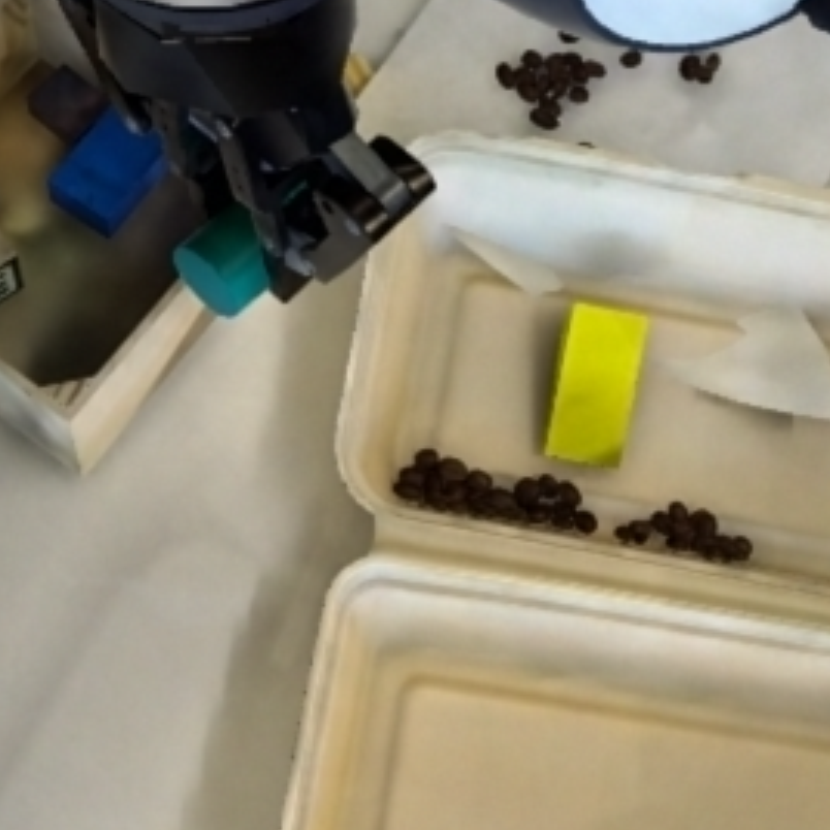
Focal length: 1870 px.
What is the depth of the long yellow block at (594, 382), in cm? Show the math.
True size ≈ 5.9 cm
Opposite edges: (579, 460), (609, 307)
Size in pixels = √((609 − 579)² + (460 − 307)²) = 156 px
Depth = focal length × true size / size in pixels = 1870 × 5.9 / 156 = 70.7 cm
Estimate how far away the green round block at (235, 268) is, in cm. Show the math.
True size ≈ 2.9 cm
Opposite edges: (201, 226), (258, 297)
Size in pixels = √((258 − 201)² + (297 − 226)²) = 91 px
Depth = focal length × true size / size in pixels = 1870 × 2.9 / 91 = 59.6 cm
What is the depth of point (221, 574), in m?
0.685
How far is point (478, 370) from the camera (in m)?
0.725
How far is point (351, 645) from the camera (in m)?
0.645
